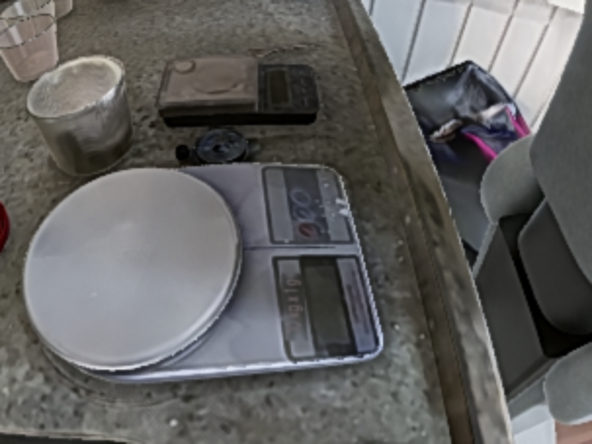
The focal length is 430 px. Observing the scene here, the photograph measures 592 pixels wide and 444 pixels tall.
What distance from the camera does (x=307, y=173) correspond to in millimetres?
325

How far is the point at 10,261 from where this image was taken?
0.28 m

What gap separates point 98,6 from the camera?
1.768 ft

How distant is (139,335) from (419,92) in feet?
2.80

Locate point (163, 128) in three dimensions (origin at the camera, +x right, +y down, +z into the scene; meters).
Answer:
(-0.119, -0.086, 0.372)

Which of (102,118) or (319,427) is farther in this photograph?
(102,118)

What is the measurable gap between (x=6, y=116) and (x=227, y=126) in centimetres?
25.1

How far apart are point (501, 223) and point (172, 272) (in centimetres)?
32.0

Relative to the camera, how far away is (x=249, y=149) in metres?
0.36

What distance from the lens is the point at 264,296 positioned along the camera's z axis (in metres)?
0.25

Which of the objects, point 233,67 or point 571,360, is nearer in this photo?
point 571,360

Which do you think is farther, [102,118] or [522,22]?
[522,22]

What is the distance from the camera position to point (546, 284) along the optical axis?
0.33 m

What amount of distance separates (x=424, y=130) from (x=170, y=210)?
2.473 ft

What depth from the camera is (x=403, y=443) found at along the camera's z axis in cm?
22.2

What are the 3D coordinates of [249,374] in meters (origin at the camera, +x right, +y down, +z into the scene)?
(-0.028, 0.090, 0.244)

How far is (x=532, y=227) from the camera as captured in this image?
0.35 metres
